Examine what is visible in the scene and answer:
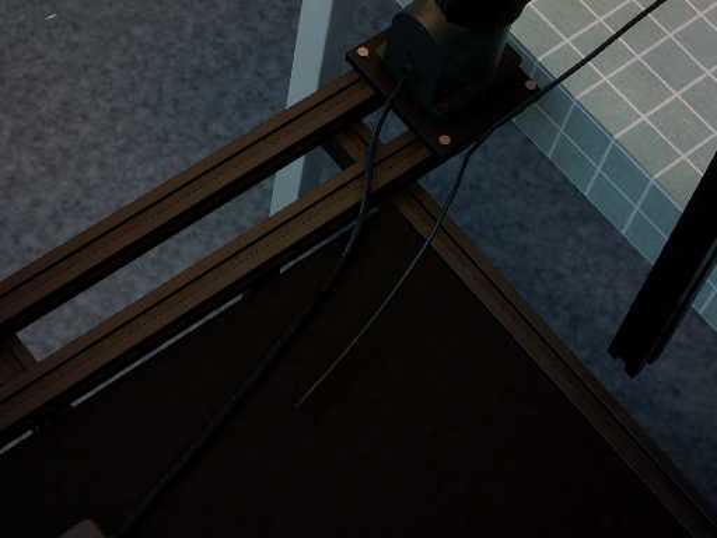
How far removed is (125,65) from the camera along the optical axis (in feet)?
7.72

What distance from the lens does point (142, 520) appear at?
128.0cm

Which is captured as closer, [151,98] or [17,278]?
[17,278]

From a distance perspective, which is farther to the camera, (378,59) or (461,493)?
(378,59)

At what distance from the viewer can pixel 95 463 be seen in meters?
1.30

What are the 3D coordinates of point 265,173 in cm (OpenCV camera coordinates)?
(-7.5, -7.7, 142.9)

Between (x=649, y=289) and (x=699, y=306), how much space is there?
0.20 m

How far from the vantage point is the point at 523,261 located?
2.28 meters

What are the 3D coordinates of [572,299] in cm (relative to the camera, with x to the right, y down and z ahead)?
(27.1, 3.8, 226.3)

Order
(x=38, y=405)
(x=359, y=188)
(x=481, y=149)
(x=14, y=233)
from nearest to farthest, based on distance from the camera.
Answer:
(x=38, y=405) < (x=359, y=188) < (x=14, y=233) < (x=481, y=149)

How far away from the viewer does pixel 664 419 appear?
7.206 ft

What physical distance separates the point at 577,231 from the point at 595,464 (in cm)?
99.3

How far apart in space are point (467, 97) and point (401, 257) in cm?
13.9

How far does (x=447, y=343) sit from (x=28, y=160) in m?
1.03

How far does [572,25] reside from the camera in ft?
5.00

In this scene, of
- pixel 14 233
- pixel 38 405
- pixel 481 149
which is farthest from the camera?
pixel 481 149

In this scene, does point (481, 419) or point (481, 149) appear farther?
point (481, 149)

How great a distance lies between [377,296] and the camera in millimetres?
1392

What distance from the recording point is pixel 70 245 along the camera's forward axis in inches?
53.29

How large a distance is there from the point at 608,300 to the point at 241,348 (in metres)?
1.00

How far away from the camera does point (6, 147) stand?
226.9cm

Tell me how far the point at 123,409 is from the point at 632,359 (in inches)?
15.39

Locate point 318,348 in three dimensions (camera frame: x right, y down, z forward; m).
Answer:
(-0.031, 0.061, 1.364)
